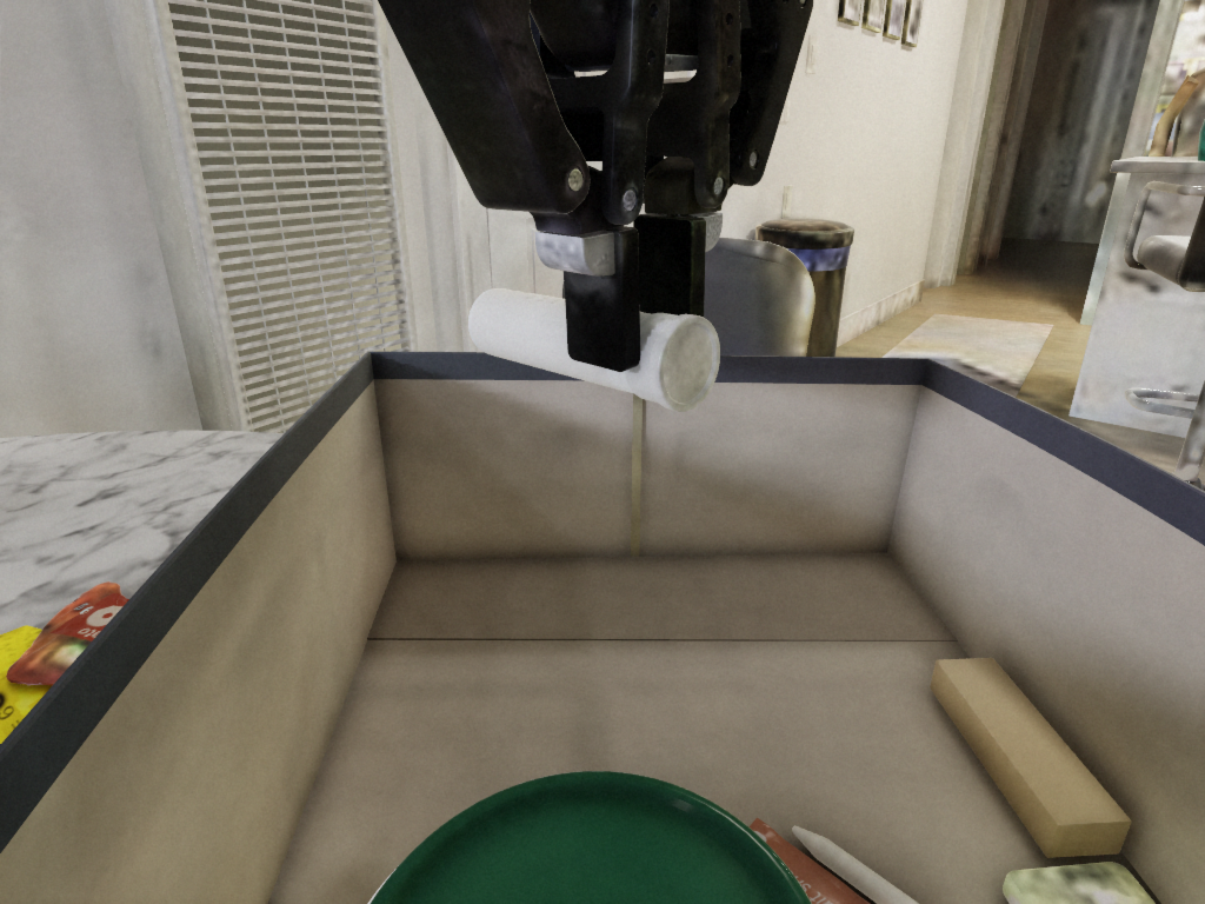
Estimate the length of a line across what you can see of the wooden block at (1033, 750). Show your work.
Actual span ≈ 2.9 cm
Edges: (995, 783), (1056, 732)
Span in the image = √((1056 − 995)² + (783 − 732)²) = 80 px
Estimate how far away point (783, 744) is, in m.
0.274
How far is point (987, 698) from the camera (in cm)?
27.5
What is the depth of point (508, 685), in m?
0.302
